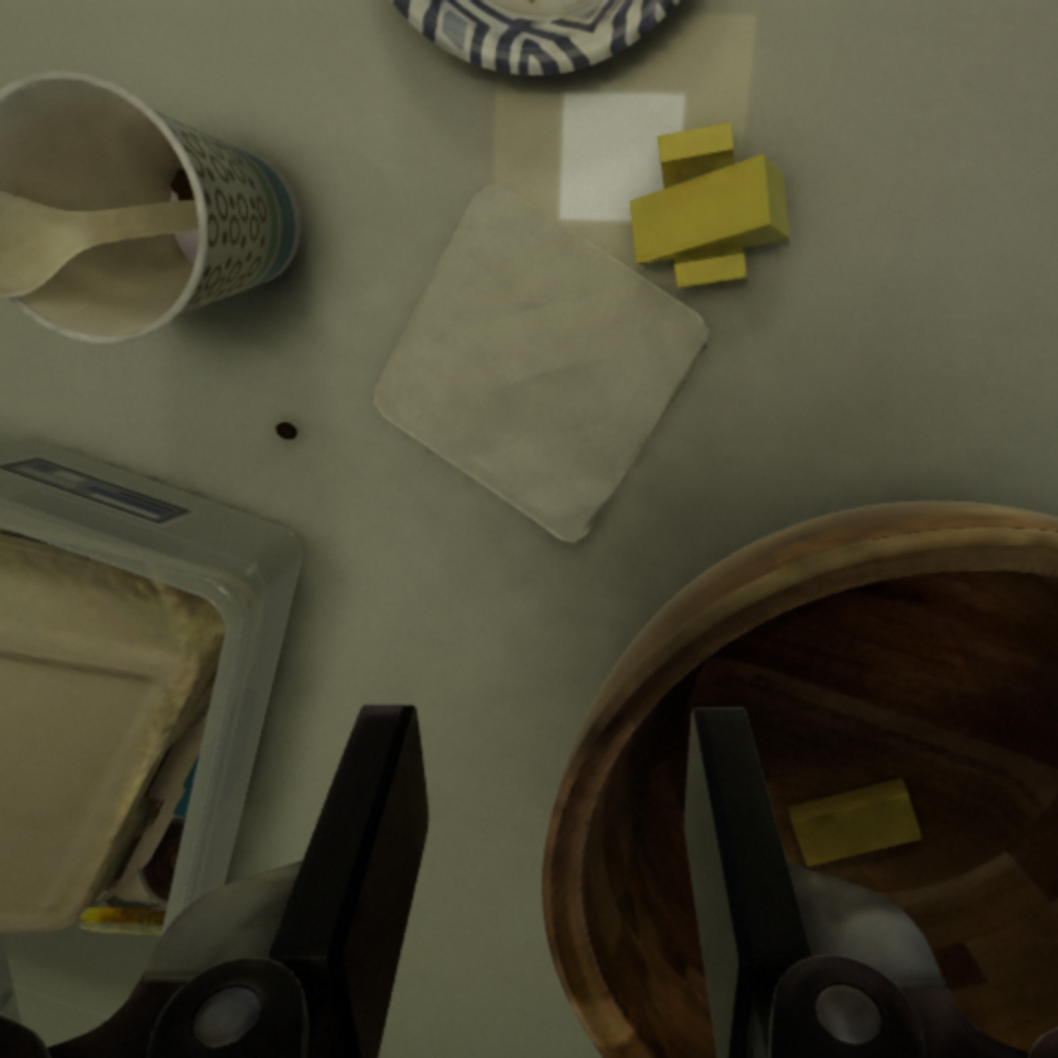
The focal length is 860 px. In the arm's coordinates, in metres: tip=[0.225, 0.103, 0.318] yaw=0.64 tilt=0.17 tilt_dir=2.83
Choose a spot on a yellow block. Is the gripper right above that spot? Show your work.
Yellow block: at (744, 219)
Spot straight below the gripper: (638, 386)
Gap right in the picture ≈ 0.043 m
Gap up in the picture ≈ 0.074 m
Picture right, in the arm's axes = (cos(yaw), sin(yaw)) = (cos(0.64), sin(0.64)) = (0.802, 0.597)
Picture up, in the arm's axes = (-sin(yaw), cos(yaw)) = (-0.597, 0.802)
Move = gap right · picture right + gap up · picture up = 0.043 · (0.802, 0.597) + 0.074 · (-0.597, 0.802) = (-0.010, 0.085) m
New position = tip + move = (0.225, 0.103) + (-0.010, 0.085) = (0.215, 0.188) m
Length of the move = √((-0.010)² + 0.085²) = 0.086 m
Lined up (within 0.02 m)? 0.086 ≥ 0.02, so no
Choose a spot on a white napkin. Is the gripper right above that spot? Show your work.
White napkin: at (546, 399)
Spot straight below the gripper: (638, 386)
Gap right in the picture ≈ -0.044 m
Gap up in the picture ≈ -0.007 m
Picture right, in the arm's axes = (cos(yaw), sin(yaw)) = (cos(0.64), sin(0.64)) = (0.802, 0.597)
Picture up, in the arm's axes = (-sin(yaw), cos(yaw)) = (-0.597, 0.802)
Move = gap right · picture right + gap up · picture up = -0.044 · (0.802, 0.597) + (-0.007) · (-0.597, 0.802) = (-0.031, -0.032) m
New position = tip + move = (0.225, 0.103) + (-0.031, -0.032) = (0.194, 0.071) m
Length of the move = √((-0.031)² + (-0.032)²) = 0.045 m
Lined up (within 0.02 m)? 0.045 ≥ 0.02, so no
